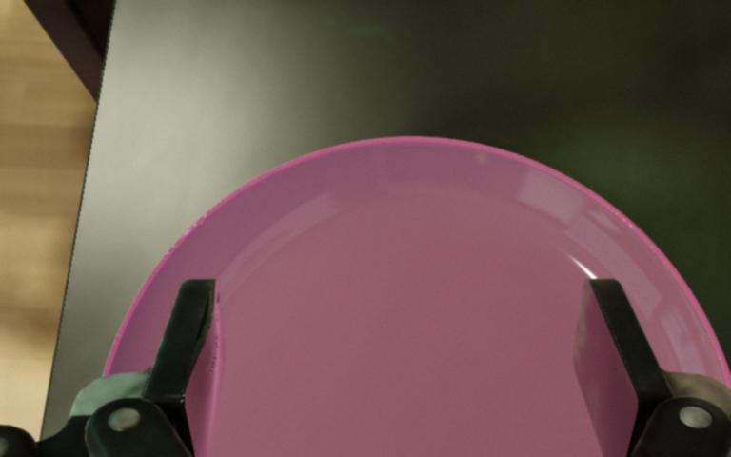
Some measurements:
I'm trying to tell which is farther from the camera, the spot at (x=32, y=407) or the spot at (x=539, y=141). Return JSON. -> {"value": "spot at (x=32, y=407)"}
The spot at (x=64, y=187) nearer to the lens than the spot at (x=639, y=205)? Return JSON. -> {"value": false}
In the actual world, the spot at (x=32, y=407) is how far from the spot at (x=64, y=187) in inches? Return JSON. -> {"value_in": 10.2}
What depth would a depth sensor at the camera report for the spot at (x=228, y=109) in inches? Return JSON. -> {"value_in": 12.1}
